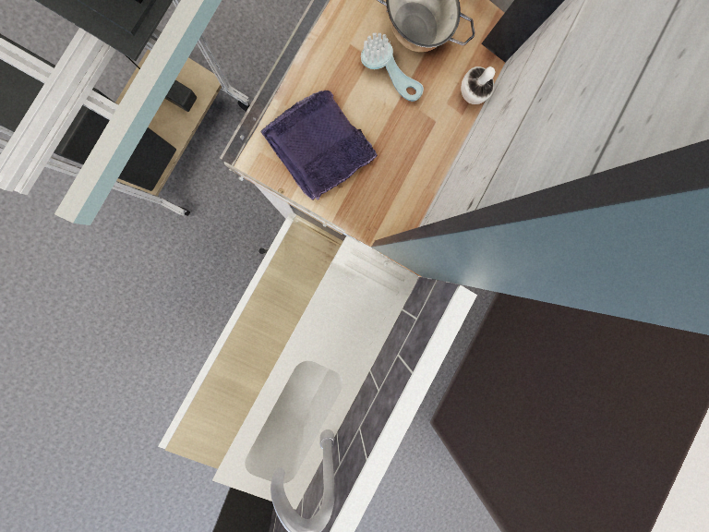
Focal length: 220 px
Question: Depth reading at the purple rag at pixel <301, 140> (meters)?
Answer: 0.284 m

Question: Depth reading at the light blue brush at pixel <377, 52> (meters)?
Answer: 0.276 m

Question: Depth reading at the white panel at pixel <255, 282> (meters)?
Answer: 0.401 m

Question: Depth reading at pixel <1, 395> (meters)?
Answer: 0.755 m

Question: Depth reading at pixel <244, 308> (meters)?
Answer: 0.402 m

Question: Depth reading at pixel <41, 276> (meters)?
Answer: 0.758 m

